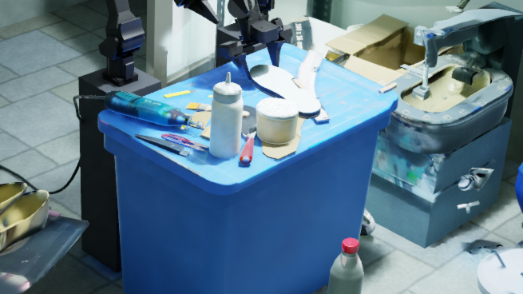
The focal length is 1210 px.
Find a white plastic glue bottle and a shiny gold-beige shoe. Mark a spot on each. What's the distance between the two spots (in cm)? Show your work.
White plastic glue bottle: at (220, 136), depth ≈ 259.1 cm
Shiny gold-beige shoe: at (33, 204), depth ≈ 266.4 cm
Gap in the image plane ≈ 44.3 cm
Depth gap = 266.4 − 259.1 = 7.3 cm
Straight-line distance = √(gap in the image plane² + depth gap²) = √(44.3² + 7.3²) = 44.9 cm
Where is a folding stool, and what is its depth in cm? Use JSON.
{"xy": [28, 264], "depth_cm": 251.4}
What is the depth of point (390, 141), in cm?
324.2
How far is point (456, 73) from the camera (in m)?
3.350
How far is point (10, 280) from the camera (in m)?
2.456
